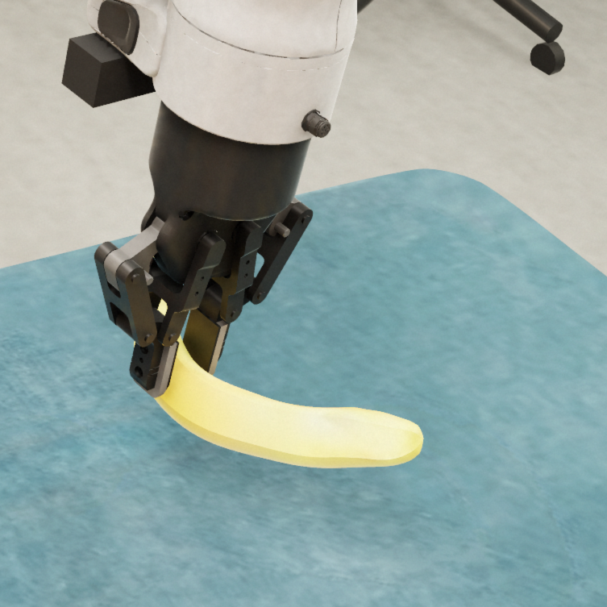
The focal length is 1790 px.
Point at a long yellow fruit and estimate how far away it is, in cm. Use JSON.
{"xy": [243, 411], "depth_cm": 93.8}
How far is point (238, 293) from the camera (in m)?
0.938
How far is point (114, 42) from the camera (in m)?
0.864
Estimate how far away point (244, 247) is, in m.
0.903
